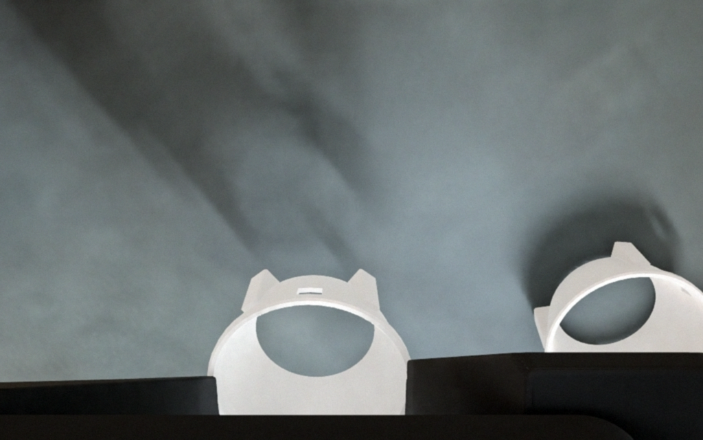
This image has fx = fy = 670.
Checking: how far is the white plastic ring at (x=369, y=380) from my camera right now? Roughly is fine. 0.14 m
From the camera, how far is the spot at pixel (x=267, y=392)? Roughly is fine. 0.14 m
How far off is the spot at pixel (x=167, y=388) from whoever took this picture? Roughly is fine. 0.10 m
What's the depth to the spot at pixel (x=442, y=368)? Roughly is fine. 0.09 m
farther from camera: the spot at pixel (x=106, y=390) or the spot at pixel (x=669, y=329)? the spot at pixel (x=669, y=329)
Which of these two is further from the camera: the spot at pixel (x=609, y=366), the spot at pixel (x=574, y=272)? the spot at pixel (x=574, y=272)
